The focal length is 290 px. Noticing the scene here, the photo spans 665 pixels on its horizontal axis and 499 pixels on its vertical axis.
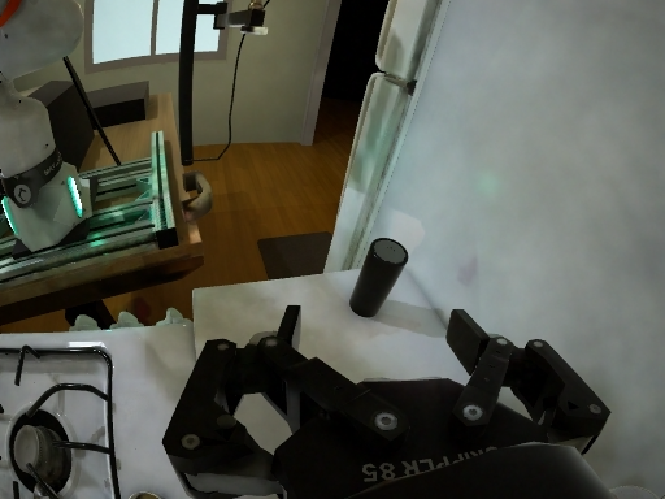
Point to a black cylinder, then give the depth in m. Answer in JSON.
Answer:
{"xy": [385, 257], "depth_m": 0.268}

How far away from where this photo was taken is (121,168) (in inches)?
21.21

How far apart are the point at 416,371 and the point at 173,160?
29.30 inches

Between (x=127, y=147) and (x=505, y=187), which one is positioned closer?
(x=505, y=187)

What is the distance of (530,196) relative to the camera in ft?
0.70

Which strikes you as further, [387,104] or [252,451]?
[387,104]

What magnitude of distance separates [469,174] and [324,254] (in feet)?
5.01

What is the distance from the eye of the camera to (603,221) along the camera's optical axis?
151mm

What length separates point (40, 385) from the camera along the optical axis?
184mm

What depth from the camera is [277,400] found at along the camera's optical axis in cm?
10.3

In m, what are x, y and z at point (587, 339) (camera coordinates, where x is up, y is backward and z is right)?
(-0.076, -0.165, 0.214)

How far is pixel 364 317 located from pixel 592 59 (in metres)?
0.35

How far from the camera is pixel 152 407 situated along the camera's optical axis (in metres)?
0.21

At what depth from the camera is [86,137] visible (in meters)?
0.64

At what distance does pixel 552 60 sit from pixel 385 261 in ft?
0.81

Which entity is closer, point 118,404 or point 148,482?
point 148,482

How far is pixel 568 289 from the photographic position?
0.607ft

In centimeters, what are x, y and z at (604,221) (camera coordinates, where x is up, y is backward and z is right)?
(2.1, -15.0, 20.8)

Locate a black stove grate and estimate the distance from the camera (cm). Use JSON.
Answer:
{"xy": [64, 386], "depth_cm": 16.3}

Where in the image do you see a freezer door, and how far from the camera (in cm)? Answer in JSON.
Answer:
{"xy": [400, 52], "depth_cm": 31.7}
